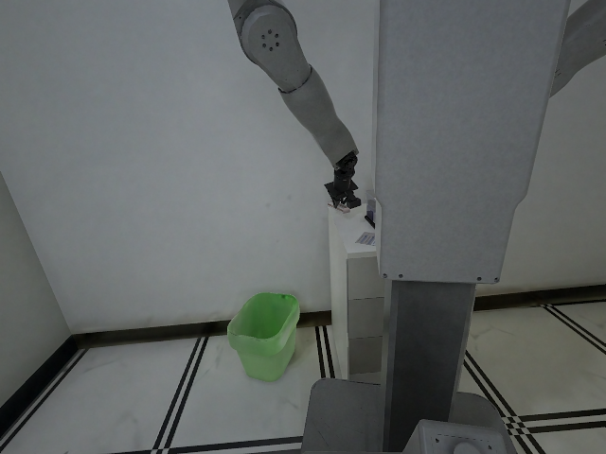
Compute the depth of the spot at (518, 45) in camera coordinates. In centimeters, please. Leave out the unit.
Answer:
29.9
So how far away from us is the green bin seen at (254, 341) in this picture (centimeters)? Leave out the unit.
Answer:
106.7
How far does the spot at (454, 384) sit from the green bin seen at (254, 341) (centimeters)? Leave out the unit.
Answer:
73.8
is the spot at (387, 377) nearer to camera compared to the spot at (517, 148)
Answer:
nope
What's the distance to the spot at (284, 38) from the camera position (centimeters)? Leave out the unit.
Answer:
56.5
